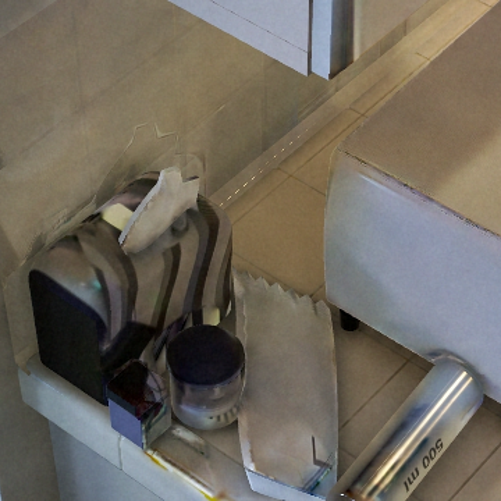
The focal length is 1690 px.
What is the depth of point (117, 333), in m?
1.342
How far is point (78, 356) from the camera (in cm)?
138.2
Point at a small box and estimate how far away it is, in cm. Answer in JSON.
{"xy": [134, 419], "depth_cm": 135.3}
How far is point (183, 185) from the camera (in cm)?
137.0
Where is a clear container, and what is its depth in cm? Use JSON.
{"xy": [227, 397], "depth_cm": 136.8}
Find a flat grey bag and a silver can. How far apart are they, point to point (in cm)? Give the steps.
Flat grey bag: pixel (305, 440), depth ~ 135.2 cm
Silver can: pixel (368, 478), depth ~ 130.4 cm
Gap in the image plane ~ 5.5 cm
Depth gap = 135.2 - 130.4 = 4.8 cm
Distance = sqrt(gap in the image plane**2 + depth gap**2) = sqrt(5.5**2 + 4.8**2) = 7.3 cm
